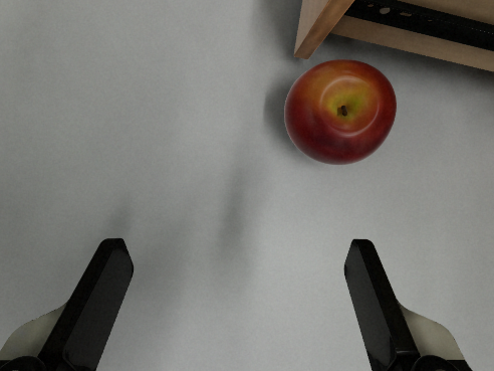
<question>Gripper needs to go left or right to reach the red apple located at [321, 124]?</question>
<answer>Right</answer>
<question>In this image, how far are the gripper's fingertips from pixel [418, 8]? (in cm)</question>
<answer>16.5 cm</answer>
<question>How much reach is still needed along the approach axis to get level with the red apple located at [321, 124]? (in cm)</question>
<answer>8.3 cm</answer>
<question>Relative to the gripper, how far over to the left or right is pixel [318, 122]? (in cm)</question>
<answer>5.1 cm to the right</answer>
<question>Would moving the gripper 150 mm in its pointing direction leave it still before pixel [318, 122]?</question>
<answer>No</answer>
